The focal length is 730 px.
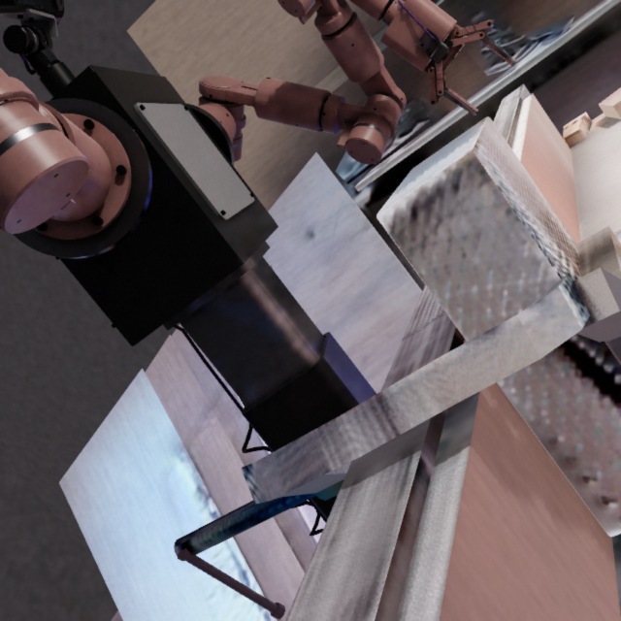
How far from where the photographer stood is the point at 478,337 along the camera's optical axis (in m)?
0.255

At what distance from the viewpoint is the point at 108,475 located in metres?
2.178

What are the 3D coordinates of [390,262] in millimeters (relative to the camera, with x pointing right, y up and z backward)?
(224, 135, -2051)

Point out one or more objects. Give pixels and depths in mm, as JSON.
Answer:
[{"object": "tan offcut block", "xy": [575, 130], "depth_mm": 1057}]

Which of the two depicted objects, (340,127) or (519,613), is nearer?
(519,613)

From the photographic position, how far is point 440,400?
0.257 m

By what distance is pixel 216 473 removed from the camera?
2142 mm

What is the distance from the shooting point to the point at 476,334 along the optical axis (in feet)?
0.990

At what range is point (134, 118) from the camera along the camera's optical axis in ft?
2.730

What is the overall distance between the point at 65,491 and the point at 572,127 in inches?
71.05

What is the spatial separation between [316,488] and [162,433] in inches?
72.49

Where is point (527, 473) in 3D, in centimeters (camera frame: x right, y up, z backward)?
(8.5, -6.3, -28.6)

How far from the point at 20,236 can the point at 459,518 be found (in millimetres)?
657

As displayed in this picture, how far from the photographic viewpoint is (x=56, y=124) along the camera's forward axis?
0.615 metres

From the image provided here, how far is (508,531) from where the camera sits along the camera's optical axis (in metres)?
0.246

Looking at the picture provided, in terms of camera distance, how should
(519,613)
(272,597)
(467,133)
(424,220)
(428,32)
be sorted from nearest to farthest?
1. (519,613)
2. (424,220)
3. (467,133)
4. (428,32)
5. (272,597)

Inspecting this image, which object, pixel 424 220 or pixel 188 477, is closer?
pixel 424 220

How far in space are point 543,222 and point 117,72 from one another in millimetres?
712
